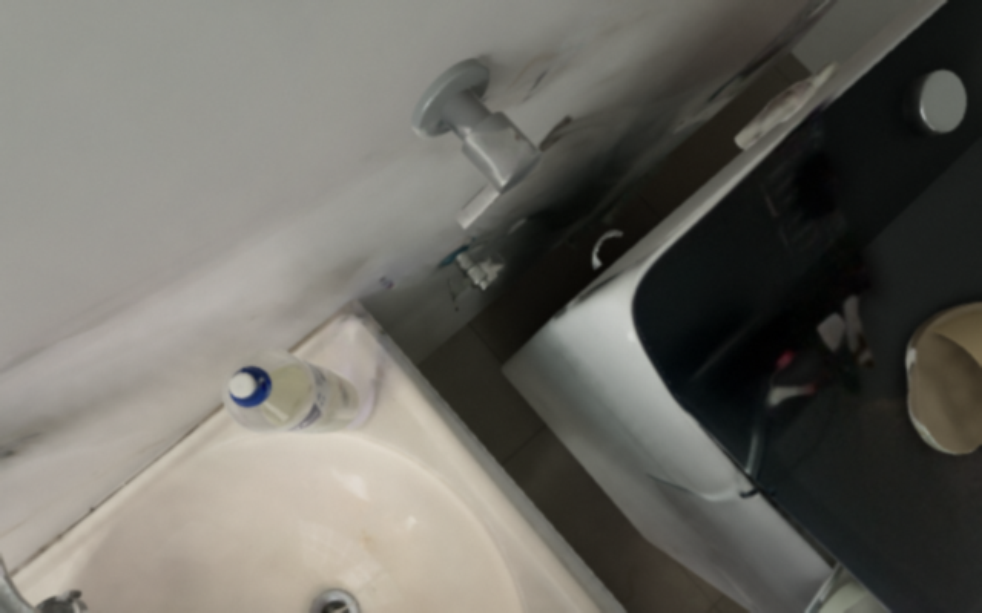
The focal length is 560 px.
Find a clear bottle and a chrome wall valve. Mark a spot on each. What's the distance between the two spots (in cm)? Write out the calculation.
Clear bottle: pixel (326, 408), depth ≈ 44.6 cm
Chrome wall valve: pixel (439, 111), depth ≈ 34.5 cm
Difference across the image ≈ 22.7 cm
Depth difference = 44.6 - 34.5 = 10.1 cm
Straight-line distance = √(difference across the image² + depth difference²) = √(22.7² + 10.1²) = 24.8 cm
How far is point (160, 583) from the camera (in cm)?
61.0
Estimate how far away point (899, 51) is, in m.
0.547
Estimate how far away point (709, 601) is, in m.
1.376
